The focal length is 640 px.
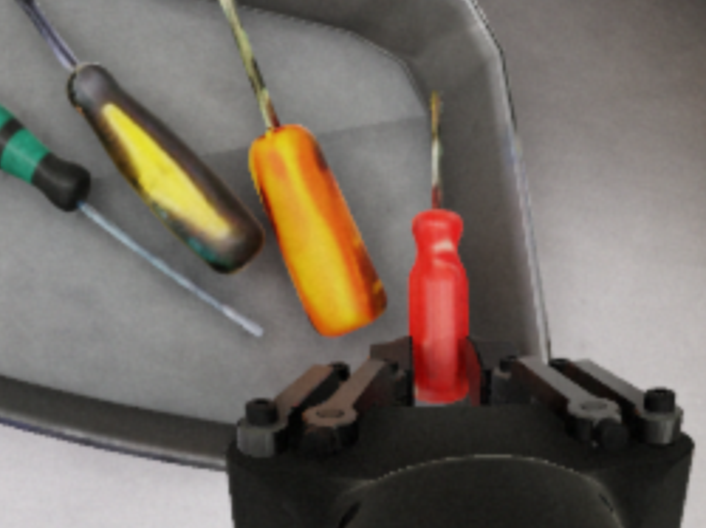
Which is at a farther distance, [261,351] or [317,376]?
[261,351]

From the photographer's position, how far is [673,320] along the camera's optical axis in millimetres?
329

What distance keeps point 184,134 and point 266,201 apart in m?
0.064

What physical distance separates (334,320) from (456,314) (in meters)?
0.054

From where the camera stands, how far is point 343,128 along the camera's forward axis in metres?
0.310

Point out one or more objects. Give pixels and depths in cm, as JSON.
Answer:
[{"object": "small red screwdriver", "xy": [436, 258], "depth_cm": 21.9}]

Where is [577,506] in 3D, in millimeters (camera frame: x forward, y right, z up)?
(78, 29, -33)

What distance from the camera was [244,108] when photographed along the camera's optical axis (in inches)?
11.82

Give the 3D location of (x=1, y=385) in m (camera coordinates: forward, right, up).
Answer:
(0.229, -0.142, -0.052)

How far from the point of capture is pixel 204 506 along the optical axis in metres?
0.253

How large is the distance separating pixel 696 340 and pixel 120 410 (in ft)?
0.994

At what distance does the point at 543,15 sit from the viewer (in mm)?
367

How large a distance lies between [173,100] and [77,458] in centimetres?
17.1

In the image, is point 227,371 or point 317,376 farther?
point 227,371

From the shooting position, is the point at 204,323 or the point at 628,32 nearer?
the point at 204,323

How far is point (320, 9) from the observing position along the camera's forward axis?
0.313m

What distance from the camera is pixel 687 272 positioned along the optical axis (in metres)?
0.340

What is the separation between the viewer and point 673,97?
0.376 meters
